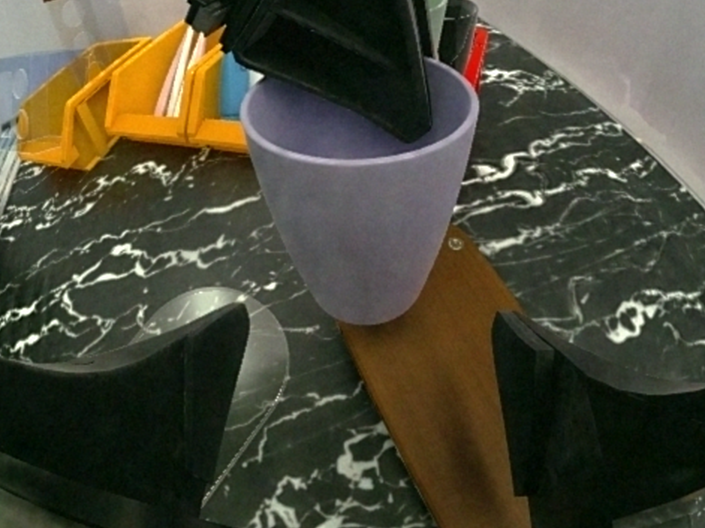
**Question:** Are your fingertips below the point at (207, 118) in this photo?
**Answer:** yes

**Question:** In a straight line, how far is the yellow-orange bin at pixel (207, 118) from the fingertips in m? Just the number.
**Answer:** 0.300

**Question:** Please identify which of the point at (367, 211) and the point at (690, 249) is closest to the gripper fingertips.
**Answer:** point at (367, 211)

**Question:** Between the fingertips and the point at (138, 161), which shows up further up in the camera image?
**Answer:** the point at (138, 161)

